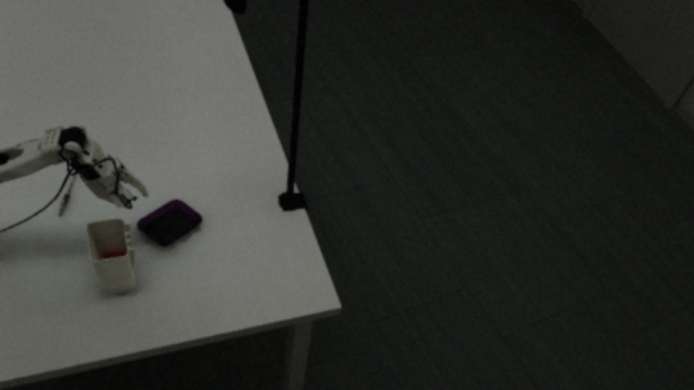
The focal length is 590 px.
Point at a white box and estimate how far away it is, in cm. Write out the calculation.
Location: (108, 240)
Endpoints: (107, 220), (117, 292)
Size in the image = sqrt((117 - 107)^2 + (292 - 220)^2) = 73 px
Real size ≈ 13.3 cm
Depth = focal length * real size / size in the image = 590 * 13.3 / 73 = 107.5 cm
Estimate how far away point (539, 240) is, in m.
2.451
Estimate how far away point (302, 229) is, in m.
1.283
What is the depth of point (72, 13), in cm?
156.7
